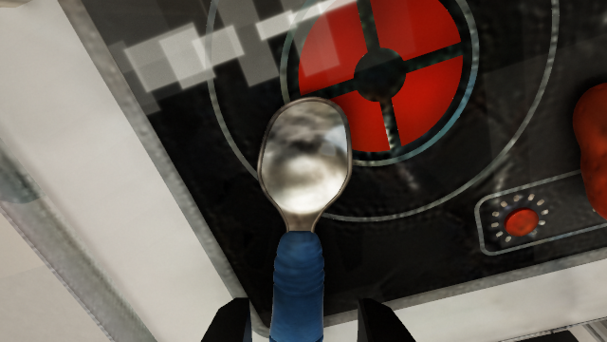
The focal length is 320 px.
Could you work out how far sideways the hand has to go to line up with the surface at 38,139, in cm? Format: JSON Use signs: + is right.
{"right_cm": -9.4}
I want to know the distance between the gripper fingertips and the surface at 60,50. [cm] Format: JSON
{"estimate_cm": 12.0}
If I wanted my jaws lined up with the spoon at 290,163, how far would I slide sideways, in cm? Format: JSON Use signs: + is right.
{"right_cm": -0.5}
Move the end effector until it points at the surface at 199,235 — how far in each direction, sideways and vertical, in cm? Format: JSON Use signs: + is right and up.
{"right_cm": -4.1, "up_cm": 2.2}
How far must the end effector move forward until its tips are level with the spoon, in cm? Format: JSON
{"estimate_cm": 1.6}
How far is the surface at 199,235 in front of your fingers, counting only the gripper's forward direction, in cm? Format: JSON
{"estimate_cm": 1.7}
